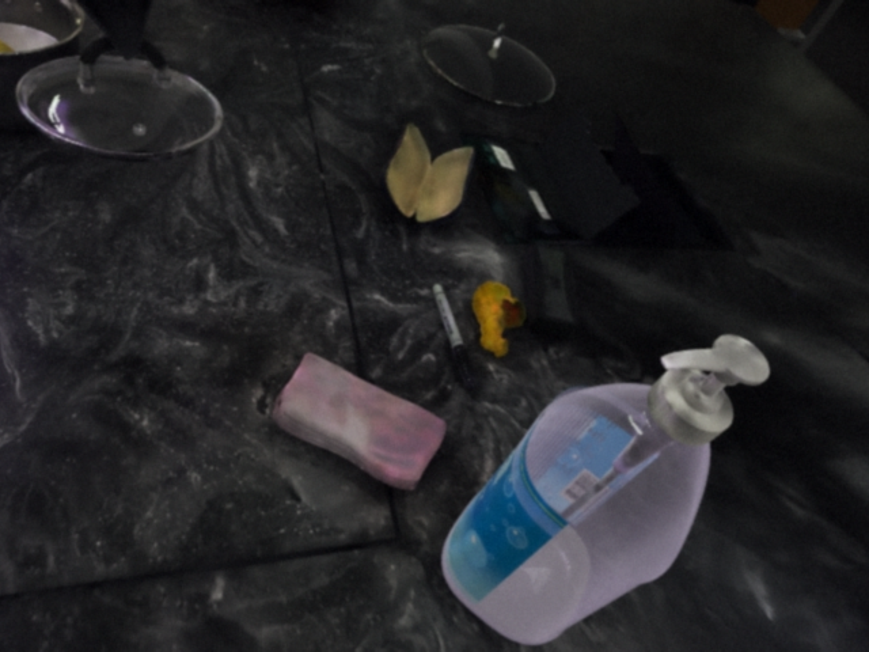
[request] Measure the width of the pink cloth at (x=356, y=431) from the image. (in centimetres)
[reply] 6.9 centimeters
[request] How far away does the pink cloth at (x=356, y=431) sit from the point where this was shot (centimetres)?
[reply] 53.5 centimeters
